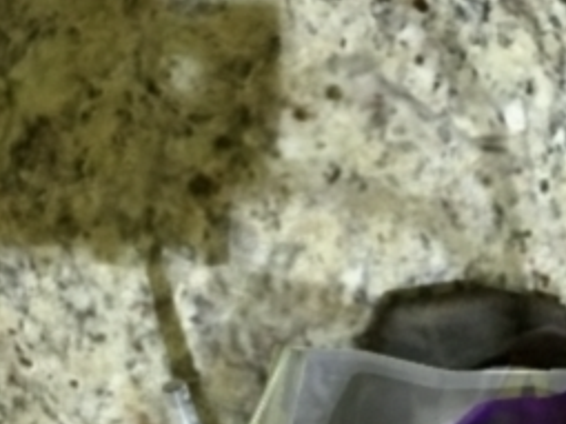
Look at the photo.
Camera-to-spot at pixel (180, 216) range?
Roughly 15.8cm.
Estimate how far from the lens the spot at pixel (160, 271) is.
Roughly 15.9cm.
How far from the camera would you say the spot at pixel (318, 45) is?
Roughly 15.3cm.
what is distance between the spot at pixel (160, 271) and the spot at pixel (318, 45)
Roughly 8.7cm.
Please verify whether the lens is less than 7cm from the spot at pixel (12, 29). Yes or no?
No.
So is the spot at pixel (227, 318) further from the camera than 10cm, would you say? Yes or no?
Yes.
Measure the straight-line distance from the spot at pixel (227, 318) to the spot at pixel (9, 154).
Roughly 9.4cm.
